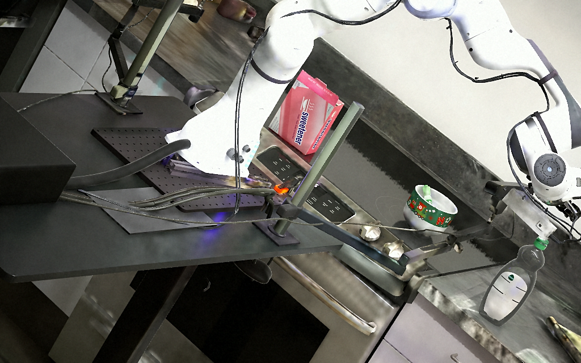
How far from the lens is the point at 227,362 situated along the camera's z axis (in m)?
5.021

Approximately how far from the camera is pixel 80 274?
3.826m

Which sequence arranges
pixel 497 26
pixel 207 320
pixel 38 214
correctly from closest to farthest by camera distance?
pixel 38 214, pixel 497 26, pixel 207 320

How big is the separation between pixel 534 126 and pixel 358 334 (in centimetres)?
76.5

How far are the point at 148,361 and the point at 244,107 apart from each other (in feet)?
3.081

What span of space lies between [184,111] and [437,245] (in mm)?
710

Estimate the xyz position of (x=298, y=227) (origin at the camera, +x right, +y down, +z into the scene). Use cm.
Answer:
(1.9, 10.6, 458.0)

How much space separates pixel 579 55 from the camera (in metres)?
5.219

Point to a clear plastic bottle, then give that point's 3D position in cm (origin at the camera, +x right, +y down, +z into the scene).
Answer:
[518,282], at (53.2, 23.4, 466.4)

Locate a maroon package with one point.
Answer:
(227,8)

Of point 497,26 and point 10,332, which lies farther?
point 10,332

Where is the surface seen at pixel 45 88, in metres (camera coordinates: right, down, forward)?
(-0.654, -0.247, 5.336)

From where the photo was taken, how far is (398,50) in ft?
18.039

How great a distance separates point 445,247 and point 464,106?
2.784ft

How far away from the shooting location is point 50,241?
12.643ft

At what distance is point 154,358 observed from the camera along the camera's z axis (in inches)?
203.06

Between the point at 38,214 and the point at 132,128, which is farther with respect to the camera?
the point at 132,128

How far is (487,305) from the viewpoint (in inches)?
185.21

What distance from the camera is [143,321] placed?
15.800 feet

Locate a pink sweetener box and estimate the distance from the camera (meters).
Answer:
(303,107), 5.002 meters
